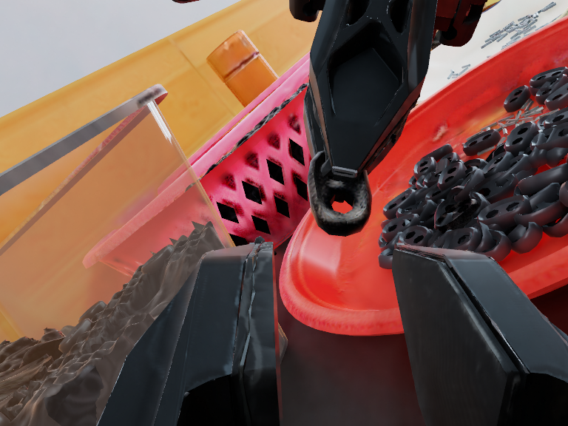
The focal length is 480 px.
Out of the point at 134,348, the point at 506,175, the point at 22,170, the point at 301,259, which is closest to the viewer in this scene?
the point at 134,348

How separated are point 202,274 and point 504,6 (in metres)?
0.496

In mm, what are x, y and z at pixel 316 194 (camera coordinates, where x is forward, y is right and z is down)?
(106, 7, -4)

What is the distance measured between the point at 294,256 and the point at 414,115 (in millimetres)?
144

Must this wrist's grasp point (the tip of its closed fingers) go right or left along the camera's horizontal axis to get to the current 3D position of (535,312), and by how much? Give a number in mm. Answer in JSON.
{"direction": "right", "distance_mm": 20}

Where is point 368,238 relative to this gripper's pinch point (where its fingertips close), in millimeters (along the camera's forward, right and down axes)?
(181, 40, 6)

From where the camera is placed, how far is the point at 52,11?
0.582 m

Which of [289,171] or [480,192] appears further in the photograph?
[289,171]

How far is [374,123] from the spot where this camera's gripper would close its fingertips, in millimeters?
31

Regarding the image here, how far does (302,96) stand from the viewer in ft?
1.140

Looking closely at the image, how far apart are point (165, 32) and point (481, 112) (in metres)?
0.551

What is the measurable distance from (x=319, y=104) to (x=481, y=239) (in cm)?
10.7

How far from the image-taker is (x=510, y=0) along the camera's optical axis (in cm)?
45.4

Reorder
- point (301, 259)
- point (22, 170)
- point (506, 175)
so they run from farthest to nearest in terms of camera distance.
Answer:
1. point (301, 259)
2. point (506, 175)
3. point (22, 170)

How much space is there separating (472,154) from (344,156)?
0.194 meters

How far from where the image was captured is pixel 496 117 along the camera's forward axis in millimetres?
298

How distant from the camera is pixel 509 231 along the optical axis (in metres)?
0.188

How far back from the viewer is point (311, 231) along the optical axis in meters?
0.293

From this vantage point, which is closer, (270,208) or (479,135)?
(479,135)

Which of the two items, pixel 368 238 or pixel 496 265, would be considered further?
pixel 368 238

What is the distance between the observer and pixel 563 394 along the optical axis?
0.149 feet

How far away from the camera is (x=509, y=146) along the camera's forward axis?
0.224 m

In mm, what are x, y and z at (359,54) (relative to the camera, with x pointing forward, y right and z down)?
(117, 18, -39)

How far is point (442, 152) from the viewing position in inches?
11.50

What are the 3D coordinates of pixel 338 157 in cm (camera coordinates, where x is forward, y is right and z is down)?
(10.5, 1.2, -1.2)

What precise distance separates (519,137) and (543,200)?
2.37 inches

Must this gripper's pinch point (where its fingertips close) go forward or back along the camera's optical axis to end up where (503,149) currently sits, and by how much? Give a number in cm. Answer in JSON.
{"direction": "forward", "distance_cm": 14.0}
